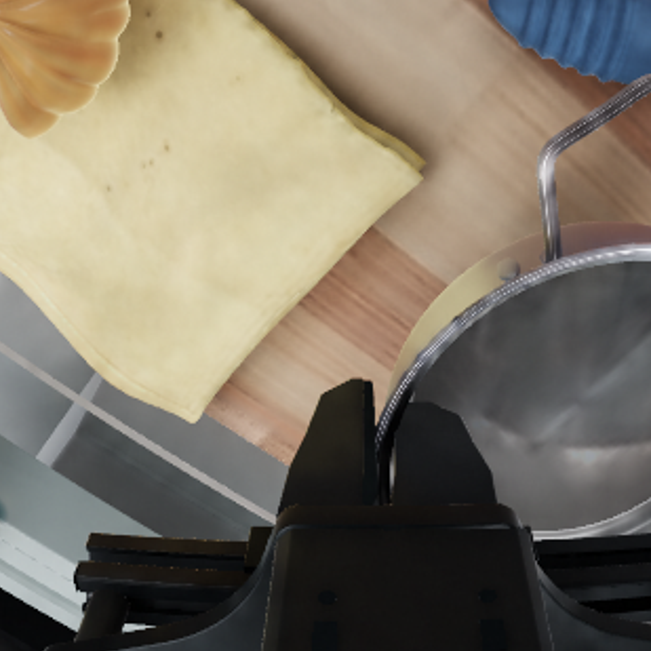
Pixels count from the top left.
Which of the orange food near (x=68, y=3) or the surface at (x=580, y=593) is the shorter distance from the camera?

The surface at (x=580, y=593).

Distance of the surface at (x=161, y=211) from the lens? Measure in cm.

19.8 cm.

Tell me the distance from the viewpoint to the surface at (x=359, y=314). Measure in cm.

21.8 cm.

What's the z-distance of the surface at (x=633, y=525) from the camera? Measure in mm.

185 mm.

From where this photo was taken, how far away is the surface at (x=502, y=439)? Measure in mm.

174 mm.

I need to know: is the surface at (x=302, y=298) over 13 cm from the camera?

Yes.

